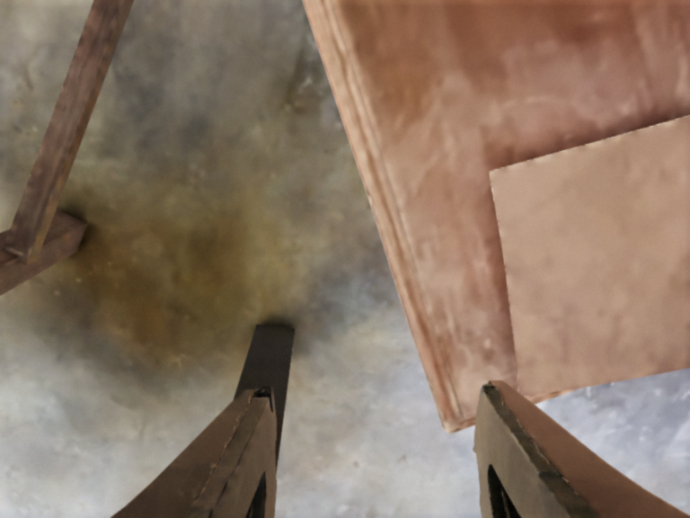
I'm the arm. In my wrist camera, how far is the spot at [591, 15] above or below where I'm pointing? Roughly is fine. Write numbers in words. up by five centimetres
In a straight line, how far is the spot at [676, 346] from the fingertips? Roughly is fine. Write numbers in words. twenty-three centimetres
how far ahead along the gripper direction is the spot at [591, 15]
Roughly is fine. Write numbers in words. eighteen centimetres
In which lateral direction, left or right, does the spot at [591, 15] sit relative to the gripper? right
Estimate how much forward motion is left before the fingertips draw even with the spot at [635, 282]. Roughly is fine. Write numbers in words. fourteen centimetres
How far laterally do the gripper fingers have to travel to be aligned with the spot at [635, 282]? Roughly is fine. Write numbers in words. right by thirteen centimetres
